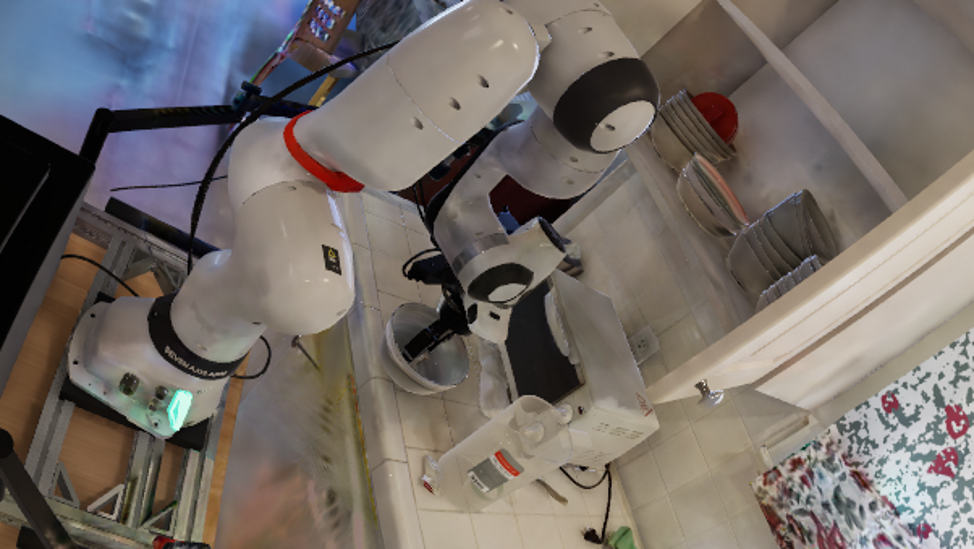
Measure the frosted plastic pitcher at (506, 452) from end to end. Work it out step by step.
True size ≈ 23.3 cm
Endpoints: (443, 493), (562, 417)
Size in pixels = √((562 - 443)² + (493 - 417)²) = 141 px
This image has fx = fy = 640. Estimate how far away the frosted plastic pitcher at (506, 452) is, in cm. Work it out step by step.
Depth = focal length × true size / size in pixels = 640 × 23.3 / 141 = 105.8 cm
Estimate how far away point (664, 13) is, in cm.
119.4
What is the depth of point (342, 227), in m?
0.601
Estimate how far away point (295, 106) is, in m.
1.079
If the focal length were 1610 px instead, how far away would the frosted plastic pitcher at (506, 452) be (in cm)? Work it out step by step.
Depth = focal length × true size / size in pixels = 1610 × 23.3 / 141 = 266.0 cm
